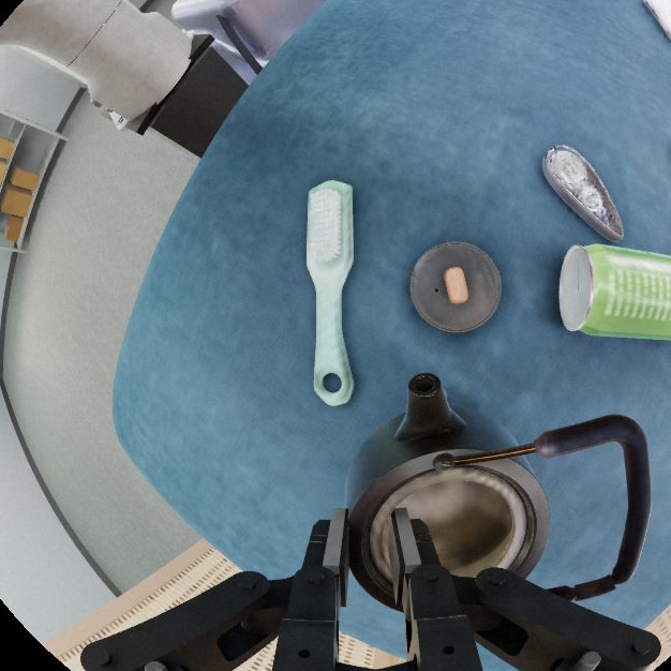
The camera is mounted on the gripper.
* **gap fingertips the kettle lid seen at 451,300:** 134 mm
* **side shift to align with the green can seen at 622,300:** right 134 mm
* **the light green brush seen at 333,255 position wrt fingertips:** left 23 mm, then up 129 mm, then forward 111 mm
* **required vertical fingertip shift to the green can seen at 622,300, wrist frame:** up 94 mm
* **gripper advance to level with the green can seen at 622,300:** 23 mm
